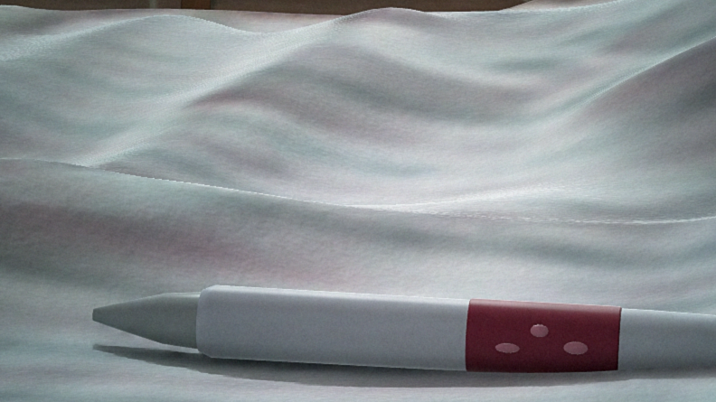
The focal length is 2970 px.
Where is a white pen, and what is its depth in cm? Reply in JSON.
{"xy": [390, 332], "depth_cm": 46.6}
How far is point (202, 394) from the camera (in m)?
0.45
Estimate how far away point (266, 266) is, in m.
0.51
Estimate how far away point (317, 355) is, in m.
0.47
